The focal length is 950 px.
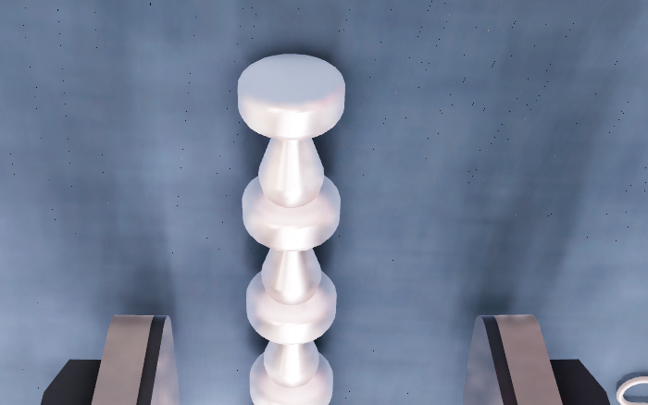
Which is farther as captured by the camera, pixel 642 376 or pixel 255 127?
pixel 642 376

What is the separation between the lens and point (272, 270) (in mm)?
116

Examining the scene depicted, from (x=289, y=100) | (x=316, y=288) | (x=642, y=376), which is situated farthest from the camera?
(x=642, y=376)

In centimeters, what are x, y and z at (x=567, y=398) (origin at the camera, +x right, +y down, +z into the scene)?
(2.8, 2.3, 11.3)

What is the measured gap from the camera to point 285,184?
0.346 feet

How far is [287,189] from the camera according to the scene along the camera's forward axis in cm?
10.6

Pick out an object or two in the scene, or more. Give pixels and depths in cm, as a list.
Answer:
- beaded rod (311,108): 9.7 cm

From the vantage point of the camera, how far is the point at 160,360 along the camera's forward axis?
0.371 ft

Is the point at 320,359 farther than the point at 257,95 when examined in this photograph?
Yes

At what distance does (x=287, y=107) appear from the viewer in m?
0.097

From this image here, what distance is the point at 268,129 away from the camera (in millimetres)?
98

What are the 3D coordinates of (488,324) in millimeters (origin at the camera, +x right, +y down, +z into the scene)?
(20, 15, 117)

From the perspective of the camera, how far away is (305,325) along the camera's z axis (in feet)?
0.385

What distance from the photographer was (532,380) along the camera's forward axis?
0.110m

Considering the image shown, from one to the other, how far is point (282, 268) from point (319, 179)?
1.4 cm
